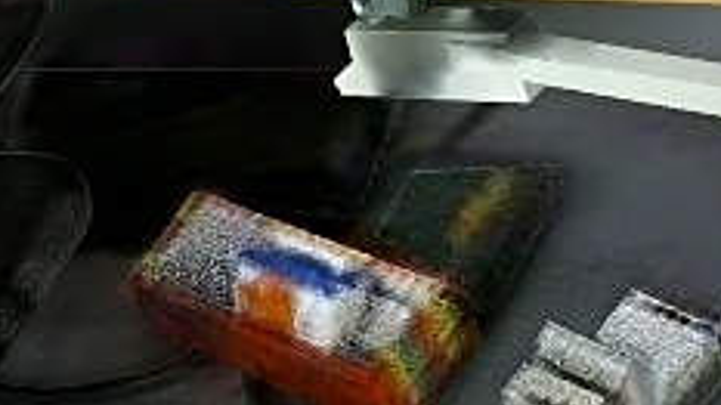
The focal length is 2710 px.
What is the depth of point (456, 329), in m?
2.273
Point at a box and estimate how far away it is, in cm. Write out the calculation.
Position in the image: (286, 313)
Endpoints: (277, 386), (333, 241)
Span in the image = √((333 − 277)² + (386 − 241)²) = 155 px
Actual span ≈ 13.7 cm
Depth = focal length × actual span ÷ span in the image = 2710 × 13.7 ÷ 155 = 239.5 cm
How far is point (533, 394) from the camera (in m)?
2.107
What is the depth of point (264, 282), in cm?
235.8
